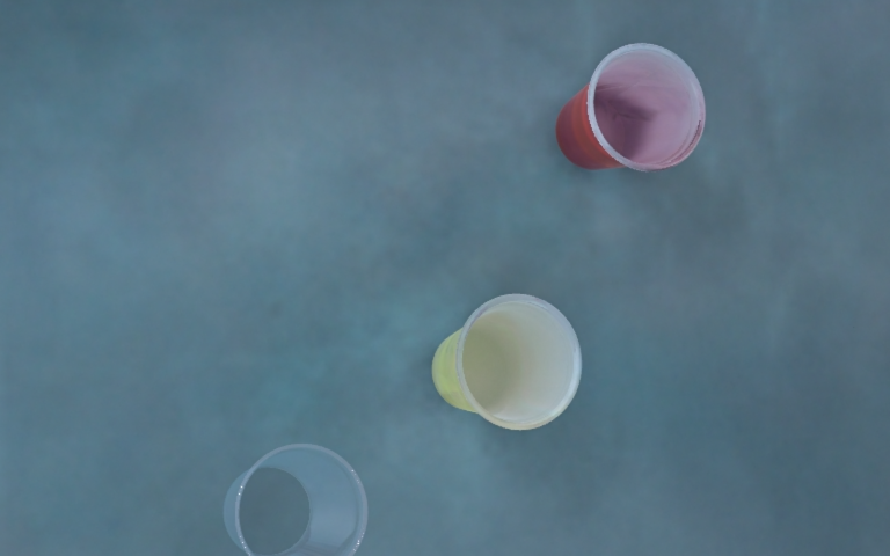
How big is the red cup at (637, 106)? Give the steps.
Physical size ≈ 8.8 cm
Edges: (563, 105), (705, 108)
Size in pixels = √((705 - 563)² + (108 - 105)²) = 142 px
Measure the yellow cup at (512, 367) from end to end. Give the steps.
Physical size ≈ 7.8 cm
Edges: (467, 411), (564, 317)
Size in pixels = √((564 - 467)² + (411 - 317)²) = 135 px
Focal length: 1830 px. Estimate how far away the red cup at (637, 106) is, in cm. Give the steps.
Depth = focal length × physical size / size in pixels = 1830 × 8.8 / 142 = 113.4 cm
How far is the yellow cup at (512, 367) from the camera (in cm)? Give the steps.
Depth = focal length × physical size / size in pixels = 1830 × 7.8 / 135 = 105.7 cm
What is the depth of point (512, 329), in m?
1.055
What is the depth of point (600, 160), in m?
1.073
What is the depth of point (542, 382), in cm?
104.0
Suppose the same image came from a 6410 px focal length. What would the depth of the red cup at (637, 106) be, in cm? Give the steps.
Depth = focal length × physical size / size in pixels = 6410 × 8.8 / 142 = 397.2 cm
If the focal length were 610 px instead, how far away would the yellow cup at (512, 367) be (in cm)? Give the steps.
Depth = focal length × physical size / size in pixels = 610 × 7.8 / 135 = 35.2 cm
